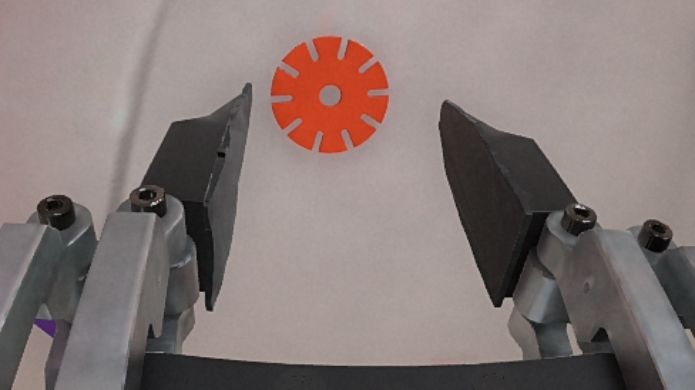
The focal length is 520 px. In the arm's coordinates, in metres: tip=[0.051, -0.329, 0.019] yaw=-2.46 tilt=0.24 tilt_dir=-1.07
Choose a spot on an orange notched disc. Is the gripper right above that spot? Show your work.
Orange notched disc: at (298, 86)
Spot straight below the gripper: (339, 95)
Offset right in the image ≈ -0.012 m
Offset up in the image ≈ 0.002 m
Image right, in the arm's axes = (cos(yaw), sin(yaw)) = (cos(-2.46), sin(-2.46)) = (-0.777, -0.630)
Image up, in the arm's axes = (-sin(yaw), cos(yaw)) = (0.630, -0.777)
Move = offset right * image right + offset up * image up = -0.012 * (-0.777, -0.630) + 0.002 * (0.630, -0.777) = (0.011, 0.006) m
Target = tip + move = (0.051, -0.329) + (0.011, 0.006) = (0.062, -0.323) m
Length of the move = sqrt(0.011^2 + 0.006^2) = 0.013 m
Lined up (within 0.02 m)? 0.013 < 0.02, so yes
